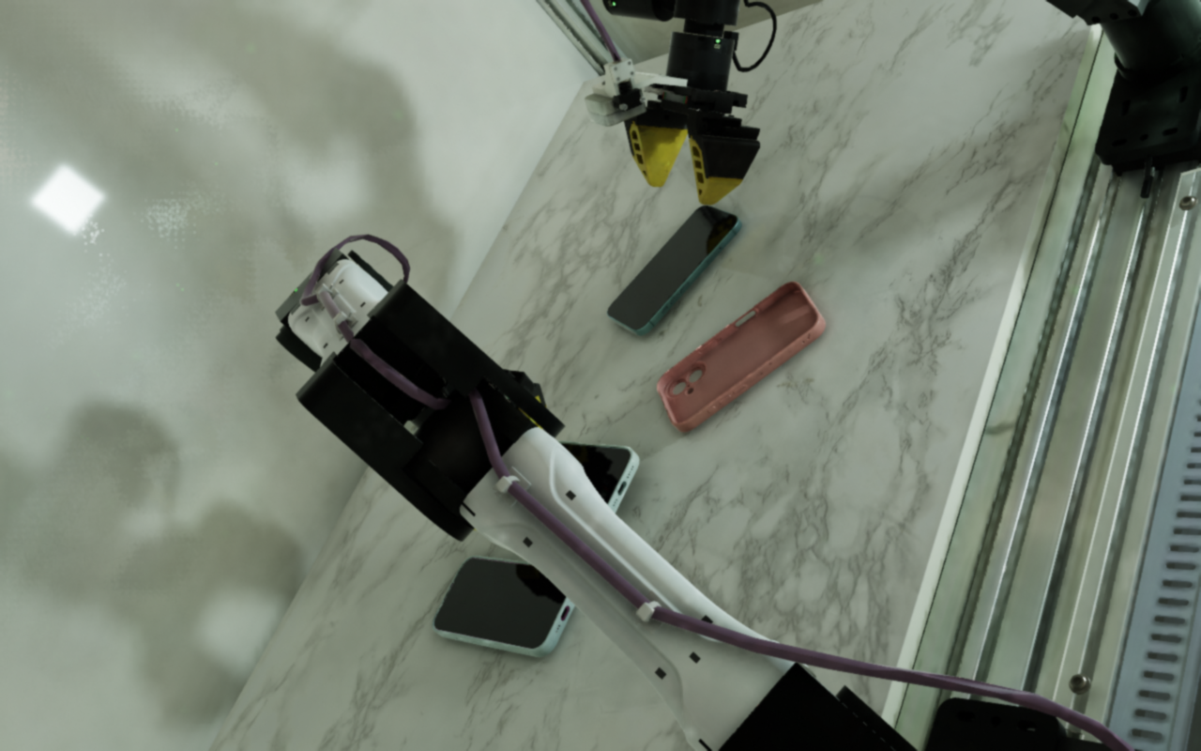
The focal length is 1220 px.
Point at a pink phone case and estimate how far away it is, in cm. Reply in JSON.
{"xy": [760, 347], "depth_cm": 101.0}
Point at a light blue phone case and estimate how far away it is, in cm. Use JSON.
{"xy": [546, 650], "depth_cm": 94.5}
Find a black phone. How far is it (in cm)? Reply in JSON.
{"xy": [518, 605], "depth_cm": 99.1}
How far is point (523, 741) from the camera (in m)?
0.908
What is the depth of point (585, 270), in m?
1.278
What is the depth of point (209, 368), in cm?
119.5
